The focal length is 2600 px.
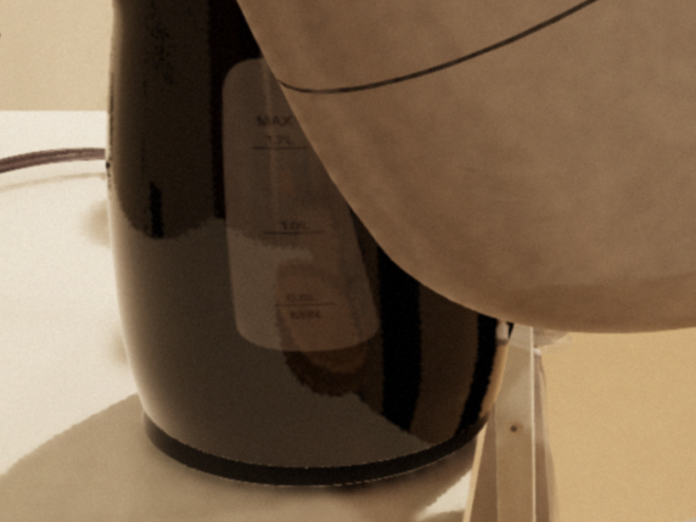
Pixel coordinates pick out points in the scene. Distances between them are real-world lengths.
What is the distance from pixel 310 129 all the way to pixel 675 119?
0.252 feet

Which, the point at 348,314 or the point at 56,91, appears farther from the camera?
the point at 56,91

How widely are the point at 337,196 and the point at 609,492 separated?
5.725 ft

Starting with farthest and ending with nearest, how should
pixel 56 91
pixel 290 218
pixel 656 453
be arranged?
pixel 656 453 → pixel 56 91 → pixel 290 218

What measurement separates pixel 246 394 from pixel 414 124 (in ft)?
1.618

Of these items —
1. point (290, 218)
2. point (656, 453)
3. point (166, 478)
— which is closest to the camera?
point (290, 218)

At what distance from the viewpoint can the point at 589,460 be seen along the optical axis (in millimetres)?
2725

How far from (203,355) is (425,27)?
1.671ft

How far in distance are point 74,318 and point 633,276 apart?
27.11 inches

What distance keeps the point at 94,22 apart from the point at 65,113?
707 mm

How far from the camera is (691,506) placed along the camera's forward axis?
2.620 m

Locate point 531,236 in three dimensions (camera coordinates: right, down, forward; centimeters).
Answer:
(3.6, -0.5, 50.6)

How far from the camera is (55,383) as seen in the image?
1108 mm

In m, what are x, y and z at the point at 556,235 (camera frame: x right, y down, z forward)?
(0.040, -0.005, 0.504)

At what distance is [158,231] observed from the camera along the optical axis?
3.206ft

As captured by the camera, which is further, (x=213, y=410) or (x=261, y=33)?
(x=213, y=410)

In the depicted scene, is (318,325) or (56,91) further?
(56,91)

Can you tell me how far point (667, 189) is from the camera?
1.645 ft

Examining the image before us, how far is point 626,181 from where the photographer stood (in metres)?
0.499

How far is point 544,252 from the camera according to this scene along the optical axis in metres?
0.507

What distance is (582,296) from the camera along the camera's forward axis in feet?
1.692

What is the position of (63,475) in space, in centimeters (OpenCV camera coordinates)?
(-11.3, 8.5, 102.6)

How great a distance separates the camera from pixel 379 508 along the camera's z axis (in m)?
0.991
